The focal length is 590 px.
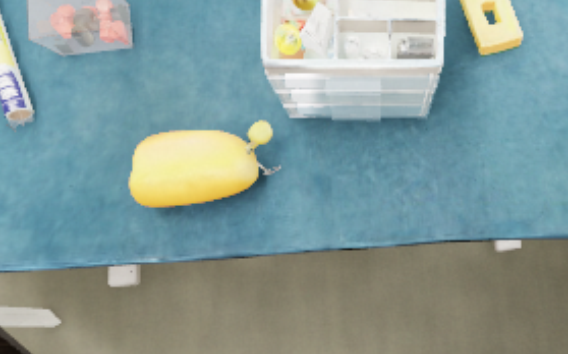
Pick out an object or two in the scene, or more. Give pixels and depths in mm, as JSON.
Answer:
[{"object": "yellow plush toy", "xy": [194, 155], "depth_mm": 831}, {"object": "small white packet", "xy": [320, 19], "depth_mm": 710}, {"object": "clear box", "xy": [98, 23], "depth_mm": 917}, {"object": "organizer", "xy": [320, 94], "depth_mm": 794}]

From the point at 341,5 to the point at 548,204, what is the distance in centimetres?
41.2

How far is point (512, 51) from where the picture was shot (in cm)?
88.3

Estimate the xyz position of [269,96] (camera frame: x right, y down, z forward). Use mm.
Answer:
(-14, -122, 931)

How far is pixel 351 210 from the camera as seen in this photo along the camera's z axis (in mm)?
866

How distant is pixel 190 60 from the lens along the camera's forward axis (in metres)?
0.968

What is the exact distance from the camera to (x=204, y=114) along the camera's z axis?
0.941 m

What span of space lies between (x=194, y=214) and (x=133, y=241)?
9.0 cm

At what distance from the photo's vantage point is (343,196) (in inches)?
34.37

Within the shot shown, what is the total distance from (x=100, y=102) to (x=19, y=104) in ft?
0.335

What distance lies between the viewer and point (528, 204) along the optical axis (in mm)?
820

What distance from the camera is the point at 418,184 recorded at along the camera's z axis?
858 millimetres

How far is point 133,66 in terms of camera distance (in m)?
0.980

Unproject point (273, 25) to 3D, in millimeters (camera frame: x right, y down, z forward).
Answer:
(-7, -186, 753)
